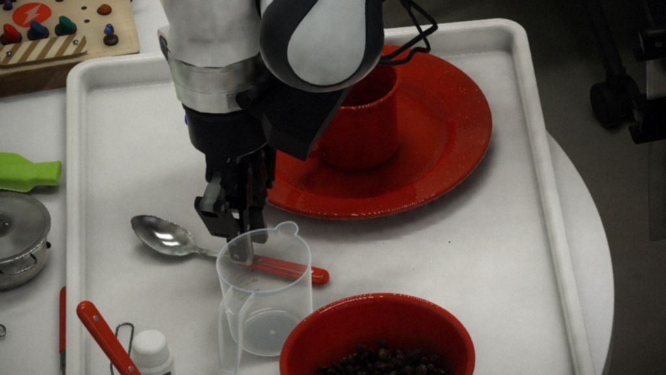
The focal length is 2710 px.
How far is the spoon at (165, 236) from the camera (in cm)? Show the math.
Physical size ~ 7.5 cm
Edge pixels: (130, 219), (203, 255)
Apparent size = sqrt((203 - 130)**2 + (255 - 219)**2) = 81 px
Depth = focal length * physical size / apparent size = 2710 * 7.5 / 81 = 250.9 cm
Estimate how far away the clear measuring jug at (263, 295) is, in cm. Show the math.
Physical size ~ 11.0 cm
Edge pixels: (262, 228), (265, 355)
Apparent size = sqrt((265 - 262)**2 + (355 - 228)**2) = 127 px
Depth = focal length * physical size / apparent size = 2710 * 11.0 / 127 = 234.7 cm
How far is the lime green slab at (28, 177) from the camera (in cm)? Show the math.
Physical size ~ 2.9 cm
Edge pixels: (26, 191), (31, 161)
Apparent size = sqrt((31 - 26)**2 + (191 - 161)**2) = 30 px
Depth = focal length * physical size / apparent size = 2710 * 2.9 / 30 = 262.0 cm
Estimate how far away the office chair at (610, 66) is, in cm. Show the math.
Physical size ~ 16.4 cm
Edge pixels: (601, 5), (618, 120)
Apparent size = sqrt((618 - 601)**2 + (120 - 5)**2) = 116 px
Depth = focal length * physical size / apparent size = 2710 * 16.4 / 116 = 383.1 cm
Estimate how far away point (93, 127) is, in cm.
261.2
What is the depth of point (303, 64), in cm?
216.8
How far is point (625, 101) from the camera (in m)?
3.682
